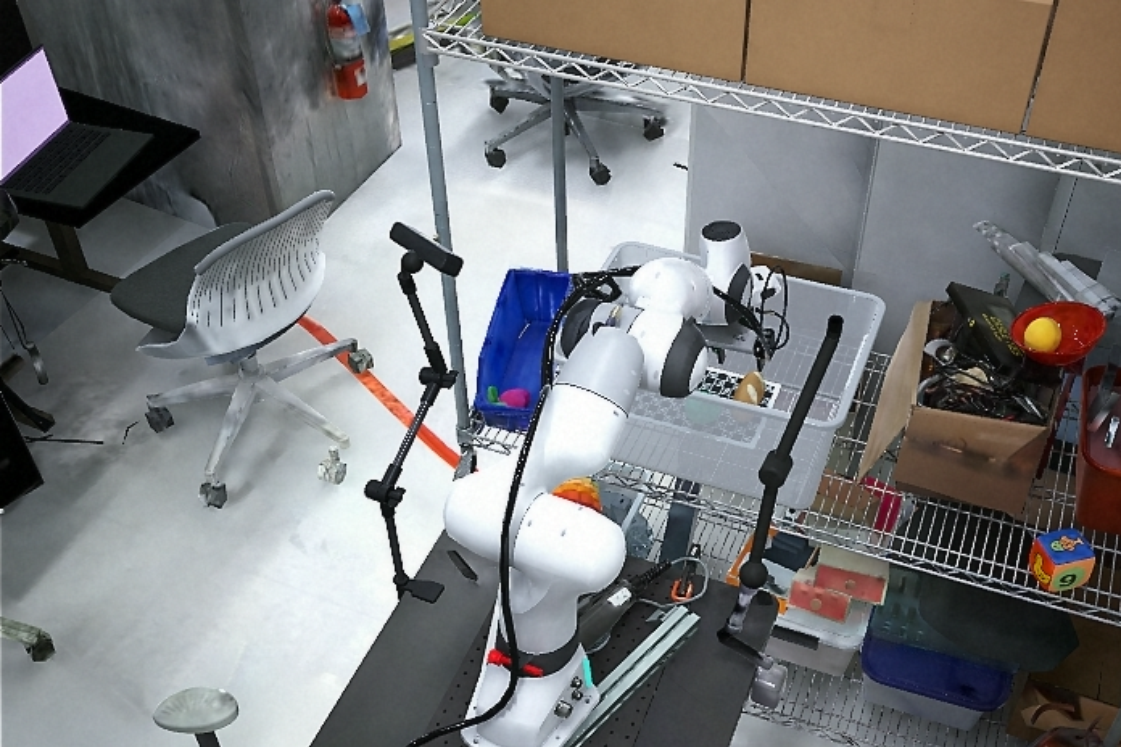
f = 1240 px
Prompt: Judging by the image, how wide do you think the colorful toy cube is? Use meters.
Response: Roughly 0.11 meters.

Prompt: How far back from the lens is the colorful toy cube? Use meters.
Response: Roughly 2.11 meters.

